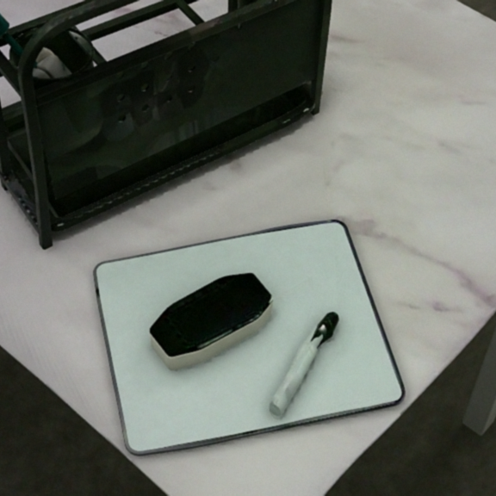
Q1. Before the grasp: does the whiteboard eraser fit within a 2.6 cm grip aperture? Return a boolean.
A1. False

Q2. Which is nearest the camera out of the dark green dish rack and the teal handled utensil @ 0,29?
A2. teal handled utensil

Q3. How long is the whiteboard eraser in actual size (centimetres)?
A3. 11.9

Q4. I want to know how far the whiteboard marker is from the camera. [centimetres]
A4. 99.4

